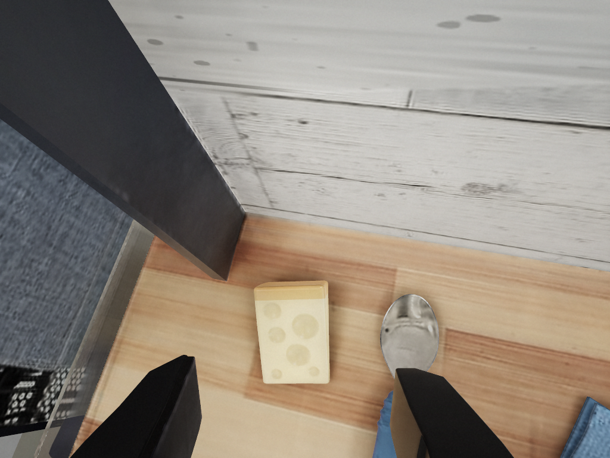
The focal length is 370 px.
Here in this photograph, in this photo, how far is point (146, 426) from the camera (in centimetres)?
7.6

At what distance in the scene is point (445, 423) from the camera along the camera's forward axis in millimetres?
78

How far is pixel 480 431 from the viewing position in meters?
0.076

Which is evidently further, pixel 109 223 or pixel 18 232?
pixel 109 223

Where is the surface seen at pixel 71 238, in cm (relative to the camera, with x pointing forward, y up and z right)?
(21.7, -0.5, -13.7)

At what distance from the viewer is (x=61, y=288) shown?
0.706ft

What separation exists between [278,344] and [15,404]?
0.476ft

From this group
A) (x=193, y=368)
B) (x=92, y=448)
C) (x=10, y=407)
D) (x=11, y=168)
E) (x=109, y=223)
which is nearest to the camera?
(x=92, y=448)

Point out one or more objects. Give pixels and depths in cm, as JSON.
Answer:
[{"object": "yellow cheese", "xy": [291, 320], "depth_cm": 19.1}, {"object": "spoon", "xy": [420, 333], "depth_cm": 20.2}]

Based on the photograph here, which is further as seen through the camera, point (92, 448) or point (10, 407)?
point (10, 407)

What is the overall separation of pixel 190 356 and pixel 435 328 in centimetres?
14.4

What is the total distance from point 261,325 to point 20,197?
13.5cm

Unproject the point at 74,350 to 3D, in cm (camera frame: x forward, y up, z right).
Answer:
(23.3, -7.7, -14.6)

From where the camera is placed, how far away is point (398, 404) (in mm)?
94

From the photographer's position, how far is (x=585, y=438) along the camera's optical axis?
173 mm

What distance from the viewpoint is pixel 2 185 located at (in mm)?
172

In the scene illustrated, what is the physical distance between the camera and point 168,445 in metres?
0.079

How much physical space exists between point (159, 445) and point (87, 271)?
0.194 m
